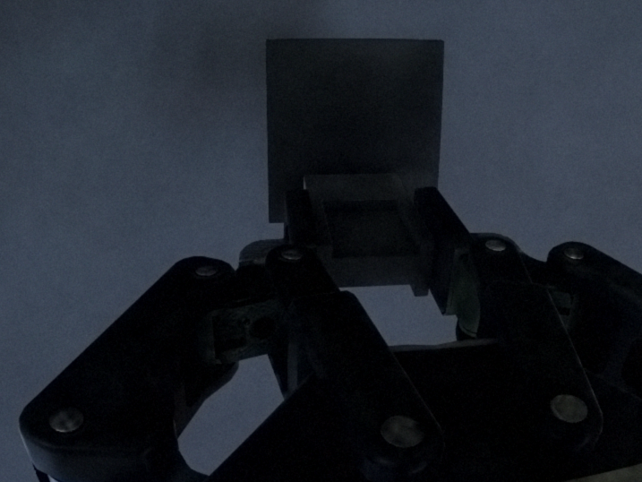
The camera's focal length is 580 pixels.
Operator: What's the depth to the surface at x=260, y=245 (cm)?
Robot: Estimated at 14.1 cm.
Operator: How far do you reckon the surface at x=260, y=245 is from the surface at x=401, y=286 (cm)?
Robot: About 16.7 cm apart.
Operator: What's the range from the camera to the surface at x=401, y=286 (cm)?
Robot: The surface at x=401, y=286 sits about 29.7 cm away.
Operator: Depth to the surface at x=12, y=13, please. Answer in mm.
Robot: 209 mm, roughly.
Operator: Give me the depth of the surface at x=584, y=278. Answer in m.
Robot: 0.122 m, roughly.
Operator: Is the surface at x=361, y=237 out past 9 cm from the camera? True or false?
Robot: True
